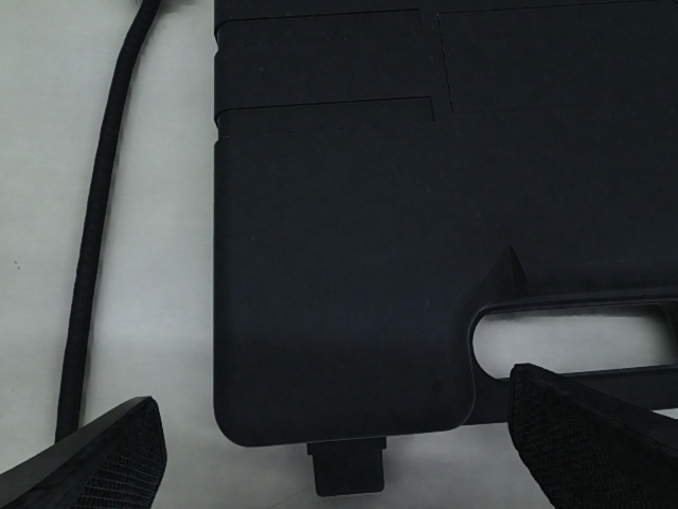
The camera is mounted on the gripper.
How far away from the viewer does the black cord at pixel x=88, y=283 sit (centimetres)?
18.7 cm.
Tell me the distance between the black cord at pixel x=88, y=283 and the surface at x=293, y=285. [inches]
4.4 in.
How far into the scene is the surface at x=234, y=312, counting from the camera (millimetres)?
131 mm.
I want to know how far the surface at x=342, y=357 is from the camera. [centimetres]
12.7 cm.
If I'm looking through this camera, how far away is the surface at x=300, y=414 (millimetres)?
124 mm.
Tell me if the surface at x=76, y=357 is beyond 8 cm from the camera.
Yes.
